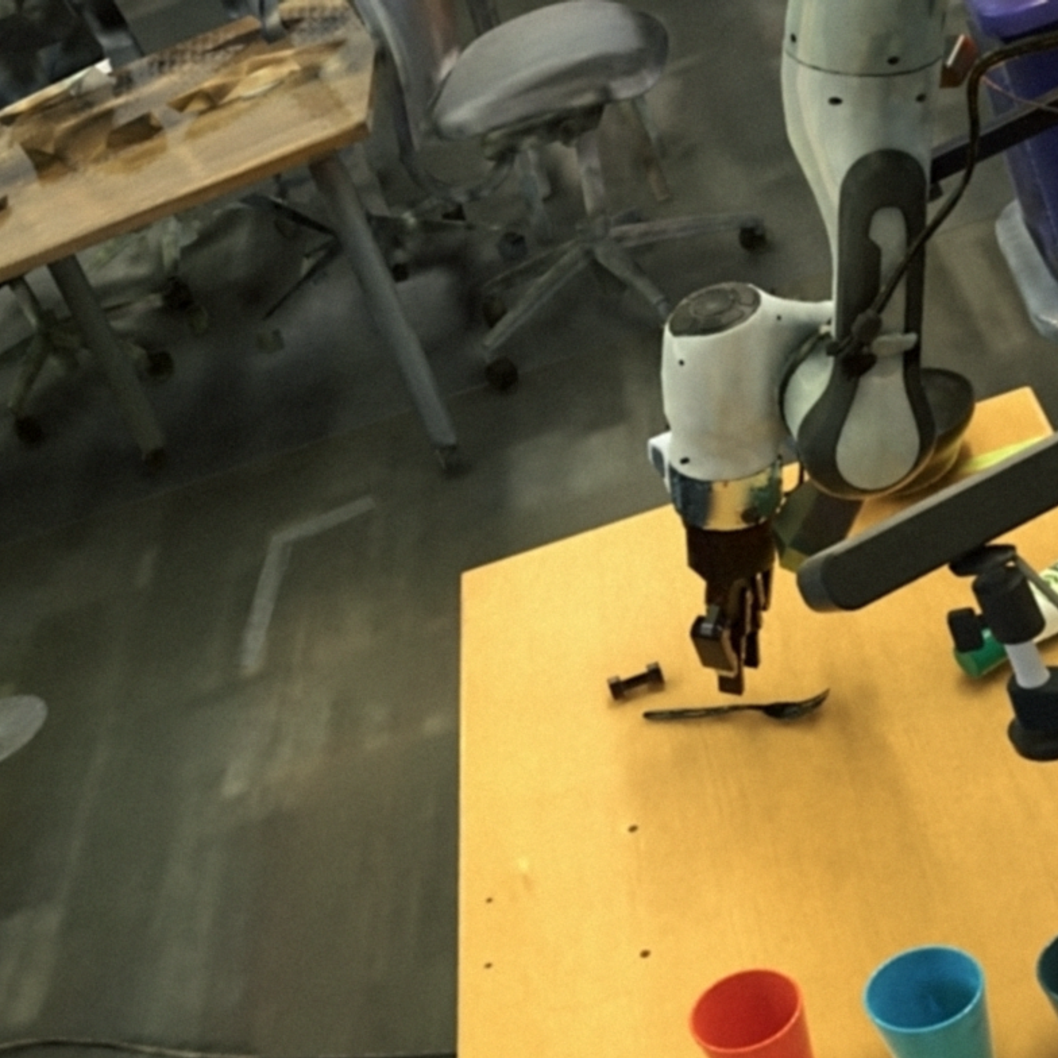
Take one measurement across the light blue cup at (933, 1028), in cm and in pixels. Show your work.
True span: about 7.1 cm
Opposite edges: (889, 1051), (987, 1002)
Span in the image = sqrt((987 - 889)^2 + (1051 - 1002)^2) = 110 px
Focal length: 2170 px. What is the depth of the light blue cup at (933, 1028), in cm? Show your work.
Distance from the camera = focal length * true span / span in the image = 2170 * 7.1 / 110 = 140.1 cm
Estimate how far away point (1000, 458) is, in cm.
205.5
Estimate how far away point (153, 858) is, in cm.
347.7
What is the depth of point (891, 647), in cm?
186.8
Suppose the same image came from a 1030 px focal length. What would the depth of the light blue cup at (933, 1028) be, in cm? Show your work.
Distance from the camera = focal length * true span / span in the image = 1030 * 7.1 / 110 = 66.5 cm
